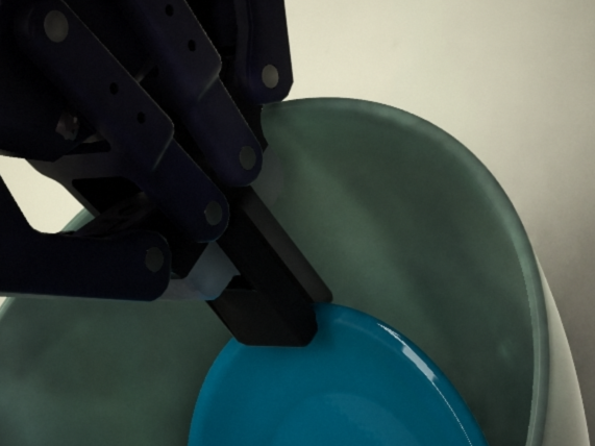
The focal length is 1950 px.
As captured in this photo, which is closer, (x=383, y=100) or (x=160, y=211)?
(x=160, y=211)

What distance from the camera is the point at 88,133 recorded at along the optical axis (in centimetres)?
37.9

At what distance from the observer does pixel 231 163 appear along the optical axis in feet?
1.33

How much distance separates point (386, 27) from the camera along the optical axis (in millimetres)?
559

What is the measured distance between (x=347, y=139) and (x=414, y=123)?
0.03 m

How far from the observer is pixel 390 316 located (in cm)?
46.4

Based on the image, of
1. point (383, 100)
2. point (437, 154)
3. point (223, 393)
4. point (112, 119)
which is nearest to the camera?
point (112, 119)

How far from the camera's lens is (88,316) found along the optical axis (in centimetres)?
46.6

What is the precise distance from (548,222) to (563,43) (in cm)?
5.4

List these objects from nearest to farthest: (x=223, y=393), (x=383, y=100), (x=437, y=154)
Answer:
(x=437, y=154) → (x=223, y=393) → (x=383, y=100)

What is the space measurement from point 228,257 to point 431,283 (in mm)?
60

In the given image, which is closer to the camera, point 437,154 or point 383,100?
point 437,154

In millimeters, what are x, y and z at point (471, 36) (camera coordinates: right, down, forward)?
(48, -51, 535)

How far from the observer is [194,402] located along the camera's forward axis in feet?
1.57

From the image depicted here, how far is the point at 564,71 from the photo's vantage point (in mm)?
508

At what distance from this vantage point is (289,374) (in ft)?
1.45

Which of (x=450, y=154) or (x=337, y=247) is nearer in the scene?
(x=450, y=154)

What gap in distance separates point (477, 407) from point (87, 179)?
11.5 centimetres

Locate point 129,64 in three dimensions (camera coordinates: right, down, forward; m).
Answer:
(-0.033, -0.032, 0.387)

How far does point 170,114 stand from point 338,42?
6.24 inches

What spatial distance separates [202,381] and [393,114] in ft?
0.34

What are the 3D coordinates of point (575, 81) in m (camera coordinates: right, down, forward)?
(0.072, -0.037, 0.504)

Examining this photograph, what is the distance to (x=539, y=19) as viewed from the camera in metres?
0.52
